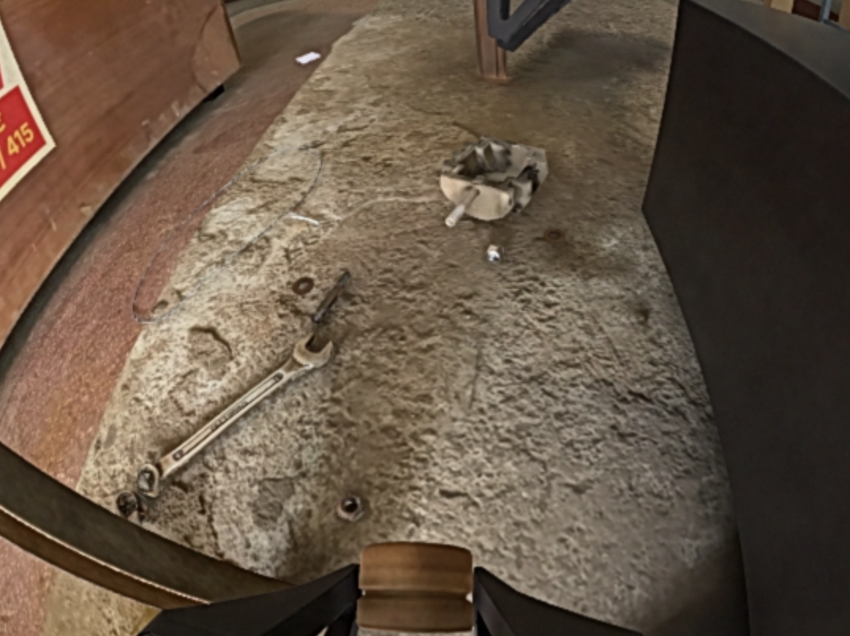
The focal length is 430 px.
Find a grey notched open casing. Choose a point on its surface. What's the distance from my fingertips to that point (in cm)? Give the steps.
Where the fingertips would meet: pixel (417, 583), depth ≈ 11.0 cm
Grey notched open casing: pixel (507, 164), depth ≈ 50.6 cm
Forward = object depth − fingertip depth = 50.6 − 11.0 = 39.6 cm
Right of the fingertips ≈ 8.7 cm
Down from the fingertips ≈ -23.2 cm
Straight-line distance = √(forward² + right² + down²) = √(39.6² + 8.7² + (-23.2)²) = 46.7 cm
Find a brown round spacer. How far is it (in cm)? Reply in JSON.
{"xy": [405, 592], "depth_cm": 9.3}
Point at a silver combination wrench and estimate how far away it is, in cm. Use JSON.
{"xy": [299, 365], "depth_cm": 34.7}
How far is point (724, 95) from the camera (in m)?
0.213
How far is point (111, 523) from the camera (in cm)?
12.6
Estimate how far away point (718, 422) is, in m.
0.234
